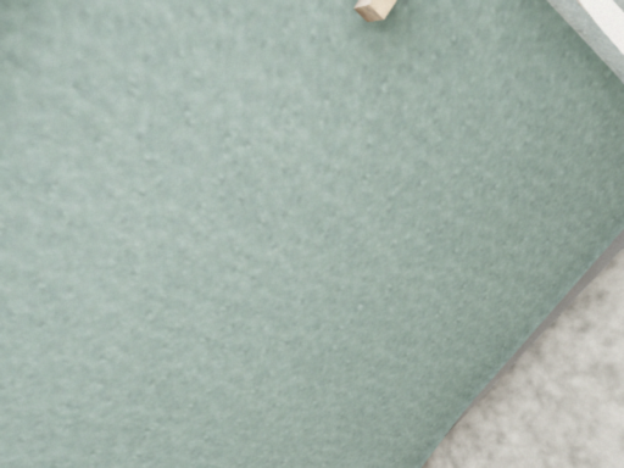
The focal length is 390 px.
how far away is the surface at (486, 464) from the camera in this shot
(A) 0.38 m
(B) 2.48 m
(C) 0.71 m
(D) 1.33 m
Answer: D
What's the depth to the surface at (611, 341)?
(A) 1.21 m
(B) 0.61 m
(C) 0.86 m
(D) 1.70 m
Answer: A
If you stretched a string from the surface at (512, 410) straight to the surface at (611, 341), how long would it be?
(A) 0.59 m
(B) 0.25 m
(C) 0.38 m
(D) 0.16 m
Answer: C
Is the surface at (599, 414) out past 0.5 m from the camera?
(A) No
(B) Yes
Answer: B
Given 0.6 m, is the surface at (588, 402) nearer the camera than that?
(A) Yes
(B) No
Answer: B
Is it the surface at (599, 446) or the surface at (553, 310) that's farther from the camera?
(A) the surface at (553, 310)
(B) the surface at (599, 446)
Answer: A
